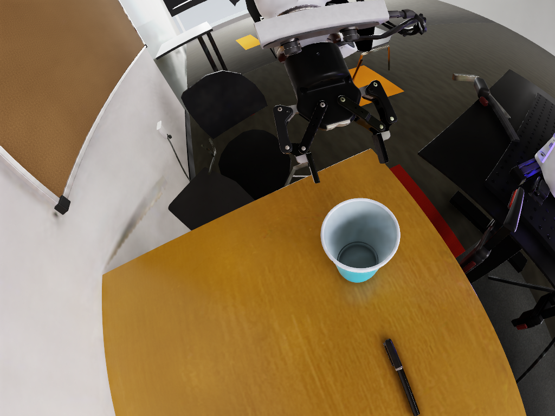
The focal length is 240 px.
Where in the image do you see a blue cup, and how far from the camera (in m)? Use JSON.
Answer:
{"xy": [361, 225], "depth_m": 0.340}

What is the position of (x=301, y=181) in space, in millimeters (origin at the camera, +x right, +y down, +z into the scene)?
(50, -56, 495)

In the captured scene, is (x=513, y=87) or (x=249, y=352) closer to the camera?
(x=249, y=352)

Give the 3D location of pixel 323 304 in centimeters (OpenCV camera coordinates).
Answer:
(7.3, 15.2, 35.4)

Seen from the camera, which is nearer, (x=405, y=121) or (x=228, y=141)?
(x=405, y=121)

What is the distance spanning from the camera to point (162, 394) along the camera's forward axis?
32.1cm

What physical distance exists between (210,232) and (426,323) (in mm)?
439

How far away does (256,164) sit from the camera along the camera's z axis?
3.197 feet

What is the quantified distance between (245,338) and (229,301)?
0.07 meters

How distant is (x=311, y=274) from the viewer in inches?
15.19

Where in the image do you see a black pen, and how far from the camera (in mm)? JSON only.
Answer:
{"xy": [412, 397], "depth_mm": 226}

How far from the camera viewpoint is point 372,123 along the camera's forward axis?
10.25 inches

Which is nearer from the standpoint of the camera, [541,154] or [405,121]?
[541,154]

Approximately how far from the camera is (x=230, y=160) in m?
1.04

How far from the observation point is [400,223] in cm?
38.7

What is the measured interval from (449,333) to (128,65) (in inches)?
72.21

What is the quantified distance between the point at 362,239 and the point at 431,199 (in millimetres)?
1041

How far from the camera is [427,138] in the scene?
134.3 centimetres

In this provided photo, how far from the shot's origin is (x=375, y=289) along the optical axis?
1.124ft
